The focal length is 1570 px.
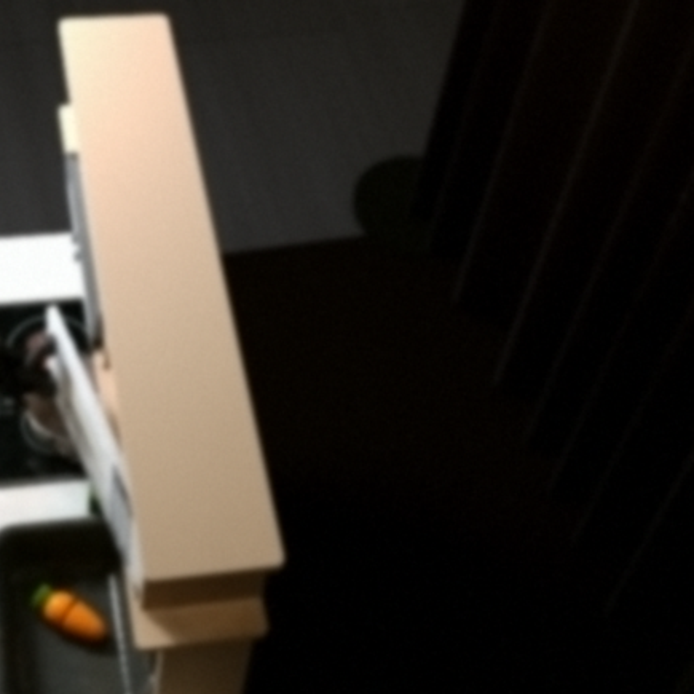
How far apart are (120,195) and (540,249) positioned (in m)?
1.16

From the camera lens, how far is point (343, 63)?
3226 millimetres

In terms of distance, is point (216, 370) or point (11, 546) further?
point (11, 546)

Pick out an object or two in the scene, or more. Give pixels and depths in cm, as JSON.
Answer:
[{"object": "microwave door", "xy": [80, 396], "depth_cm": 150.3}]

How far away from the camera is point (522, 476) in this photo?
104.43 inches

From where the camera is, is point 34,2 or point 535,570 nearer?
point 535,570

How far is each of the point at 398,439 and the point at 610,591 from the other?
42.4 cm

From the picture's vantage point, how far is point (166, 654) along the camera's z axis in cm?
157.7

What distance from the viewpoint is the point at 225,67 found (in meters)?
3.17

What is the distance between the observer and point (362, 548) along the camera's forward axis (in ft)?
8.28

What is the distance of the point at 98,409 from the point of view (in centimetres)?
147.4

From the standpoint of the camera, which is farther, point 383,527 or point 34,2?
point 34,2

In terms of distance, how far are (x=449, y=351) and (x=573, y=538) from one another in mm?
409

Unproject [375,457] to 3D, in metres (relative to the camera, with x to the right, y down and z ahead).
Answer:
(0.048, 0.183, 2.634)

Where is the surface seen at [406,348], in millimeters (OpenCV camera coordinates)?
(104, 2, 2783)

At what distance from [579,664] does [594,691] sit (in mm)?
47

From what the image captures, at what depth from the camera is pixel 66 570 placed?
187.3cm

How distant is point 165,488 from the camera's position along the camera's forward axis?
1.42 meters
